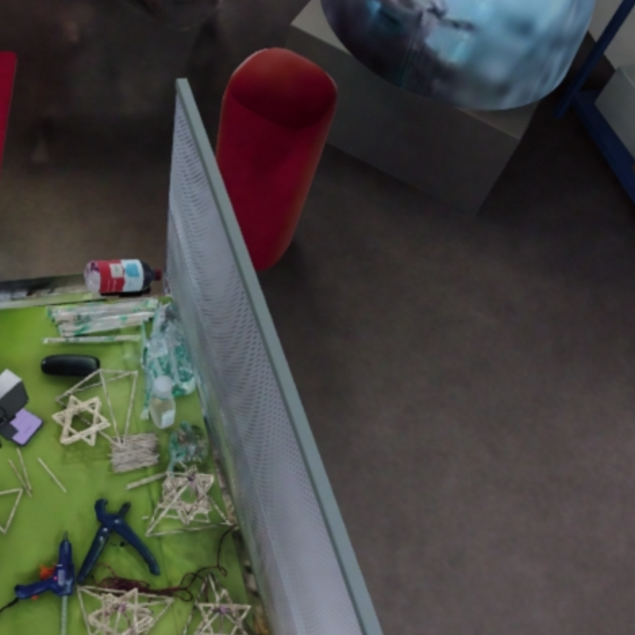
Compute the depth of the blue hot glue gun seen at (60, 581) in camera coordinates.
It's 5.0 ft away.
Compute the depth of the empty wrappers seen at (169, 357) in camera coordinates.
It's 5.9 ft away.
Compute the depth of the wrapped sticks seen at (66, 324) in camera coordinates.
It's 6.0 ft away.
Compute the depth of the surface at (147, 443) in camera coordinates.
It's 5.7 ft away.
